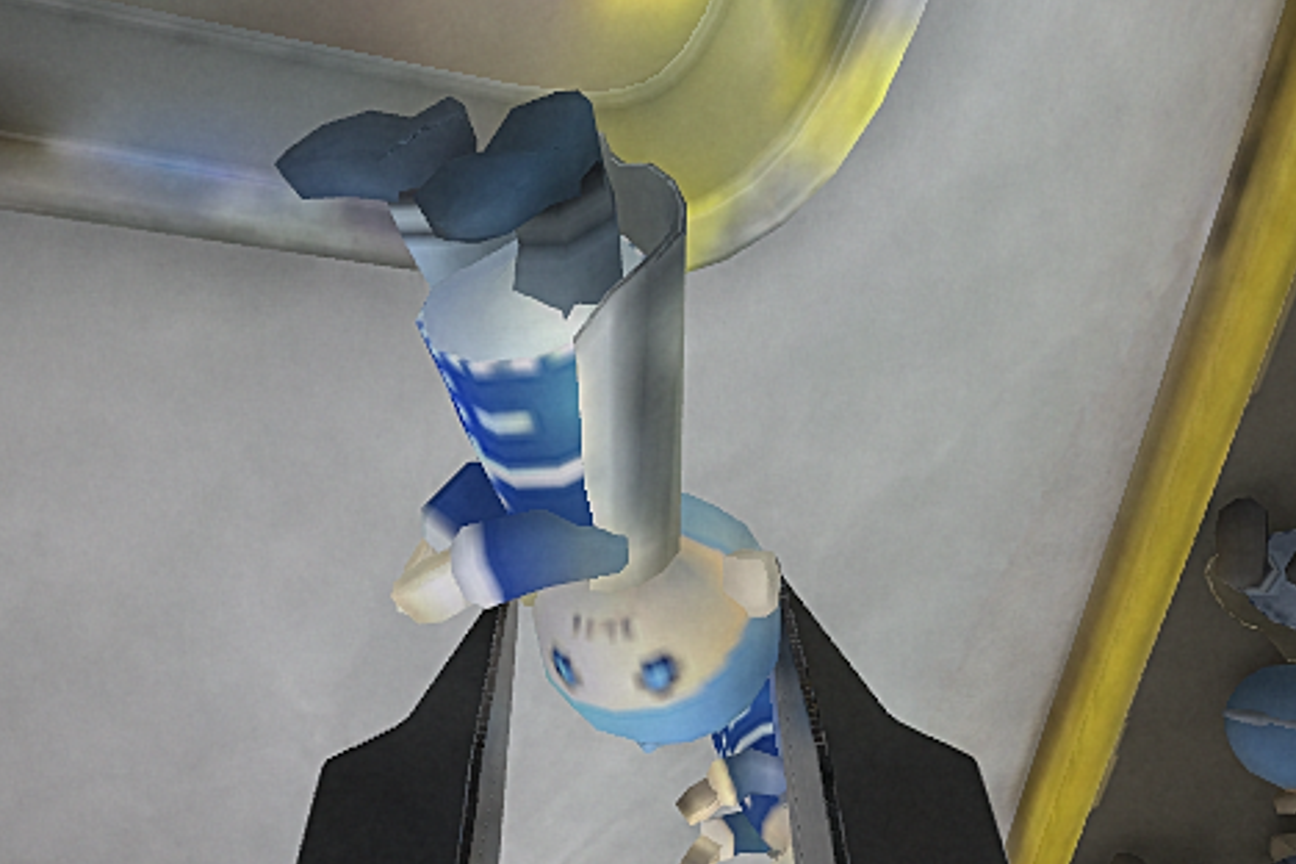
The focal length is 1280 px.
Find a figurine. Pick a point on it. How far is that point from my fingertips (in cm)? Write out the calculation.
Where the fingertips would meet: pixel (642, 574), depth ≈ 12.9 cm
Figurine: pixel (513, 281), depth ≈ 9.4 cm
Ahead = object depth − fingertip depth = 9.4 − 12.9 = -3.5 cm
Right of the fingertips ≈ -1.0 cm
Down from the fingertips ≈ -2.5 cm
Straight-line distance = √(ahead² + right² + down²) = √((-3.5)² + (-1.0)² + (-2.5)²) = 4.4 cm
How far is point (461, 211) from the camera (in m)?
0.08
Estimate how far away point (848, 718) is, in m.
0.10
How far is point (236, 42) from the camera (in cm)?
15.0
